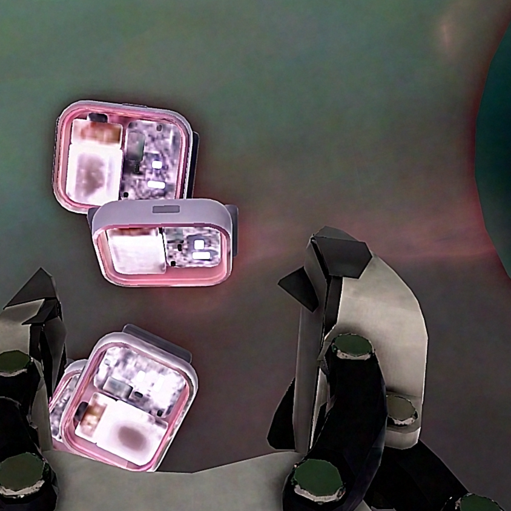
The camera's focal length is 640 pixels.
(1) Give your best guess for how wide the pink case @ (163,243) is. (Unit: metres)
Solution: About 0.049m, judging by the image.
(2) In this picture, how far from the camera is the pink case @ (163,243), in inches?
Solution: Around 8.6in.
